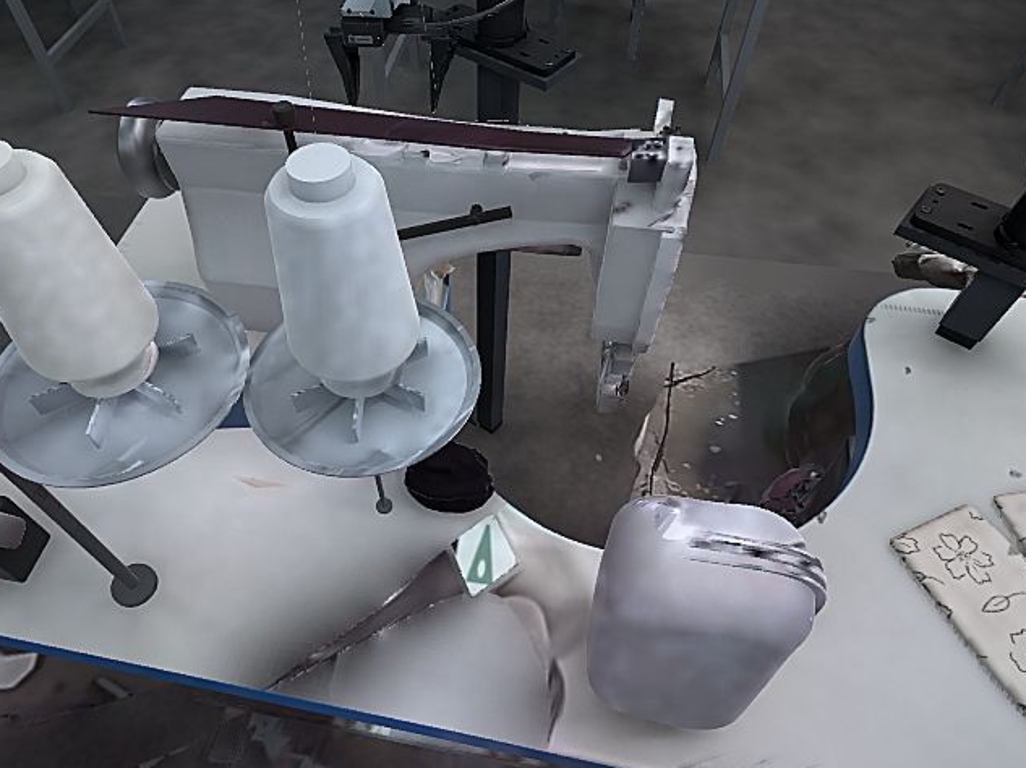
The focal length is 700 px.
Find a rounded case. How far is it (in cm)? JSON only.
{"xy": [654, 616], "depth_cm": 37.2}
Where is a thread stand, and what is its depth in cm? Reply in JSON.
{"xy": [388, 435], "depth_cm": 37.1}
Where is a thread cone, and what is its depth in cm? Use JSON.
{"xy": [5, 217], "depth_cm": 27.3}
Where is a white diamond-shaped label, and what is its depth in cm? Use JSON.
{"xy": [496, 559], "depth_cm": 62.2}
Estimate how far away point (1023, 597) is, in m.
0.582
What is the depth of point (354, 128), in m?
0.531
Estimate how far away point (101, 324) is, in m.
0.322
